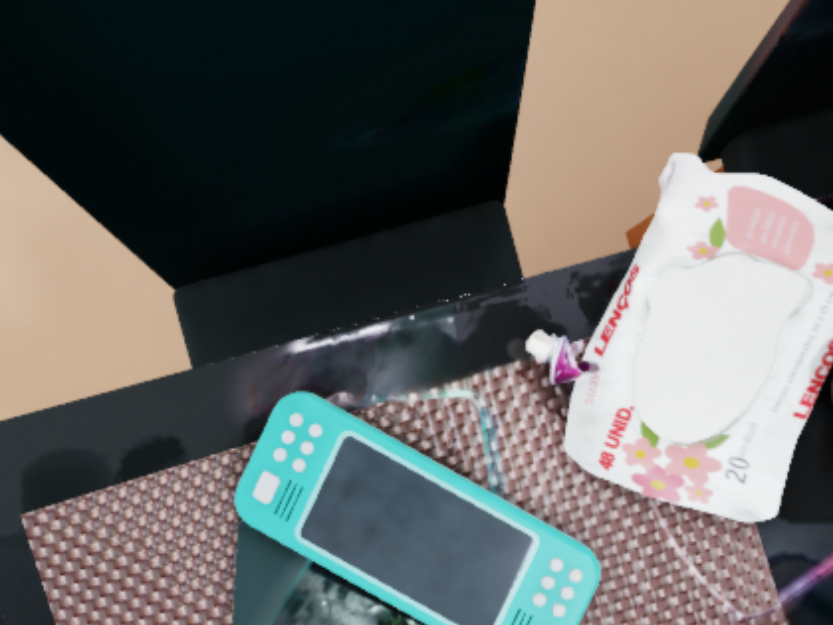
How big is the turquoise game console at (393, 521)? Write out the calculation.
True span ≈ 22.0 cm
Edge pixels: (255, 445), (577, 624)
Span in the image = √((577 − 255)² + (624 − 445)²) = 368 px
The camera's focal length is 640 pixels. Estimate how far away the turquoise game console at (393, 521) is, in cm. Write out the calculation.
Depth = focal length × true span / span in the image = 640 × 22.0 / 368 = 38.3 cm
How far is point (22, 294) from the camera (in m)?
1.21
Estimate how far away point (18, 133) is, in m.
0.49
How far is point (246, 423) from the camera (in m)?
0.41
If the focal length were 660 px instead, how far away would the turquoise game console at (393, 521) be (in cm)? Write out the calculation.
Depth = focal length × true span / span in the image = 660 × 22.0 / 368 = 39.5 cm
